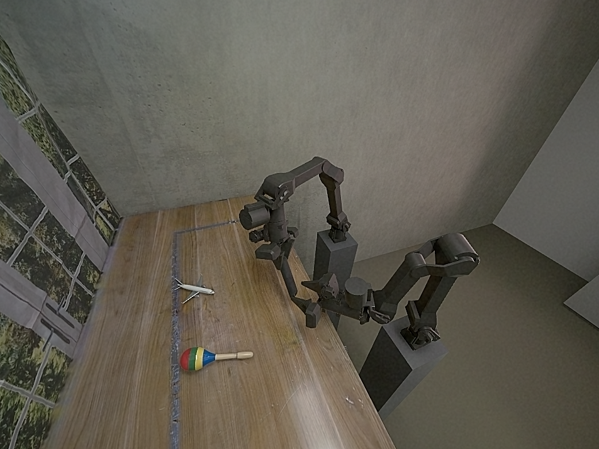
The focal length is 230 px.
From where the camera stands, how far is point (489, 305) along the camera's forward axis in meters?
1.832

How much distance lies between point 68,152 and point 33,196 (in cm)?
35.8

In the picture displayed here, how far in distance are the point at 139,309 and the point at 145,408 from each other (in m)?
0.307

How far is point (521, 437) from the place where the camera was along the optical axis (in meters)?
1.216

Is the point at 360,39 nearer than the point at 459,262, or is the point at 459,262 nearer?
the point at 459,262

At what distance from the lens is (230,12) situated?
89.7 centimetres

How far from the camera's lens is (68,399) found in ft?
1.931

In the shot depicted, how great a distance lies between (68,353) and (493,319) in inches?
93.32

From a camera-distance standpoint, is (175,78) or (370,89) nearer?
(175,78)

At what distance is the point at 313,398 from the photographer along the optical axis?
60.4 centimetres

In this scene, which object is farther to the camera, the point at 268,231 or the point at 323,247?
the point at 323,247

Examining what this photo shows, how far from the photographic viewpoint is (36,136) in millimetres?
734

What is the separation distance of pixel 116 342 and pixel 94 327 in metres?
0.104

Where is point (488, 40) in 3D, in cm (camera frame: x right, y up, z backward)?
(108.1, 105.1, -134.6)

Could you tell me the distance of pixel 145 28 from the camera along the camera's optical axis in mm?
841

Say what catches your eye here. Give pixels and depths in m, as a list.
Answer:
- maraca [195,358]: 0.622 m

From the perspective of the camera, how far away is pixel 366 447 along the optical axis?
1.750ft

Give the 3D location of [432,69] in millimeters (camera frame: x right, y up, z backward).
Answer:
(749, 873, -1326)
